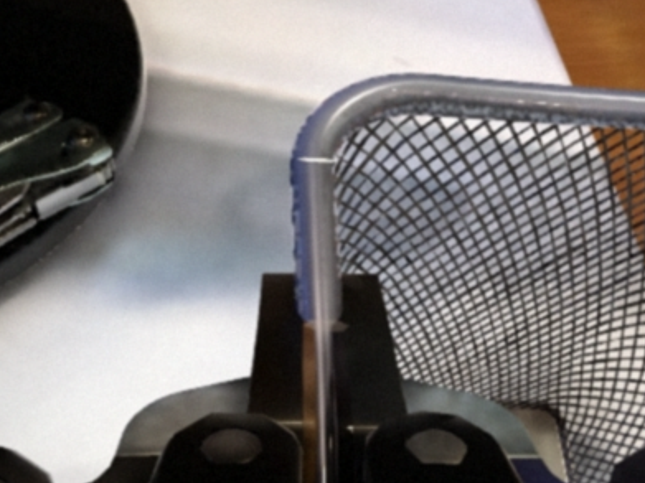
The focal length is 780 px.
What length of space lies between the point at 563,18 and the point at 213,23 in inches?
49.99

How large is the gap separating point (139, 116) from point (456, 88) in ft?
0.514

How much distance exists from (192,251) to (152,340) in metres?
0.031

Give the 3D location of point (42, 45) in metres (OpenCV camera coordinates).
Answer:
(-0.089, -0.062, 0.246)

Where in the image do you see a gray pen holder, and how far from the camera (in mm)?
(584,107), 116 mm

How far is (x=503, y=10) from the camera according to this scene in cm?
30.7

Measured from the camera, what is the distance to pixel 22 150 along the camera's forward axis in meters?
0.204

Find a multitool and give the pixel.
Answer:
[7,192]

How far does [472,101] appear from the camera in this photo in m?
0.113

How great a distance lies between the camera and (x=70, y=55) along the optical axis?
9.70 inches

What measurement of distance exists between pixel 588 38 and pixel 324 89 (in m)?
1.257

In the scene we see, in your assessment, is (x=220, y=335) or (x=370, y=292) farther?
(x=220, y=335)

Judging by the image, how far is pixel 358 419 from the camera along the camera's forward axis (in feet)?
0.239

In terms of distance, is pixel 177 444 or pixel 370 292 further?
pixel 370 292

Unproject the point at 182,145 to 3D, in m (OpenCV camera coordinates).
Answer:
(-0.046, -0.031, 0.253)

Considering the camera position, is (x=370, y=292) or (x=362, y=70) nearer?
(x=370, y=292)

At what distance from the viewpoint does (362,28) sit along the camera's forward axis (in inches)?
11.49

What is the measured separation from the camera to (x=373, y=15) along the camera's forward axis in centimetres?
29.6

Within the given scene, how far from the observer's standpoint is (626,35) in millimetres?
1418
